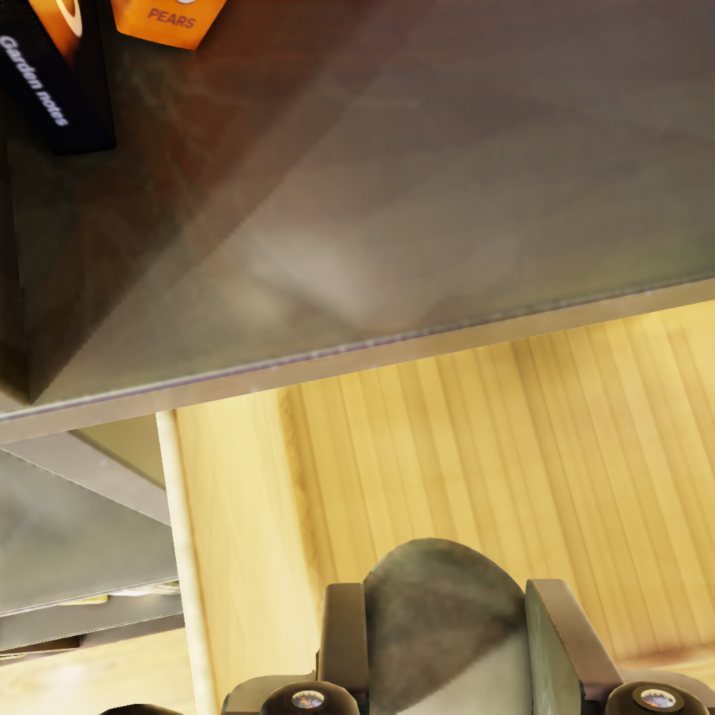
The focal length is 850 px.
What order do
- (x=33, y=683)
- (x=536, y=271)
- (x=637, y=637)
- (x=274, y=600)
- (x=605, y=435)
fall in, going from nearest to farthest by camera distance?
(x=536, y=271) → (x=274, y=600) → (x=637, y=637) → (x=605, y=435) → (x=33, y=683)

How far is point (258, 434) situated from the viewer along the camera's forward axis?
0.340 m

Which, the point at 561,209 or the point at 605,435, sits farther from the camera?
the point at 605,435

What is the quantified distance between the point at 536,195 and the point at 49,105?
0.288 ft

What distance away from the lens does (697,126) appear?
0.161 meters

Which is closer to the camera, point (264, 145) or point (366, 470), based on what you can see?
point (264, 145)

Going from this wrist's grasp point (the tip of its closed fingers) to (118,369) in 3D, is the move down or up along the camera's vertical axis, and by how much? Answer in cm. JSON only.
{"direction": "up", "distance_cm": 4.6}

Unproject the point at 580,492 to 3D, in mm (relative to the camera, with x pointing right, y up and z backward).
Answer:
(128, -77, -487)

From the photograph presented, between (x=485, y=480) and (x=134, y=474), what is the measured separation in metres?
0.308

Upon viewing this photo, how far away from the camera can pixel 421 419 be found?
501 millimetres

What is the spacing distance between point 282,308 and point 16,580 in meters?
0.400

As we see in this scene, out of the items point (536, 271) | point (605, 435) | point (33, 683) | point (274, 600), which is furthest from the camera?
point (33, 683)

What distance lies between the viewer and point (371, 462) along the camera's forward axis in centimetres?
49.4

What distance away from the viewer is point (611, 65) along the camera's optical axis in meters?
0.165

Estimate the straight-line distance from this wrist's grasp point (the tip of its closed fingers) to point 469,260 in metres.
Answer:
0.066

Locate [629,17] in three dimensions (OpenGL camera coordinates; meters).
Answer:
(0.054, 0.067, -0.168)

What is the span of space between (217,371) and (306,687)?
0.061 m

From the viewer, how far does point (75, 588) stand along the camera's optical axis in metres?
0.480

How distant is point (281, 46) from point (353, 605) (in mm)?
107

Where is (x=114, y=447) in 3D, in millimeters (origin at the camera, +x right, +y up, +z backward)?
(-55, -20, -194)

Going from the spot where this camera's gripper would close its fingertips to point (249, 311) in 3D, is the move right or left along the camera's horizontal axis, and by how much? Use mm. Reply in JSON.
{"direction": "left", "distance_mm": 35}

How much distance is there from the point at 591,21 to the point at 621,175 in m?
0.034

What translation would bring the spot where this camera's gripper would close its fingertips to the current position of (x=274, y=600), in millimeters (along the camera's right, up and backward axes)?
(-42, -31, -130)

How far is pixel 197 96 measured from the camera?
0.165 meters

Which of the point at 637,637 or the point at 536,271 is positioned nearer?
the point at 536,271

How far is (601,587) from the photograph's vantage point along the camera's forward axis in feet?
1.547

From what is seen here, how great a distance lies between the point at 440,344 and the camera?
0.517ft
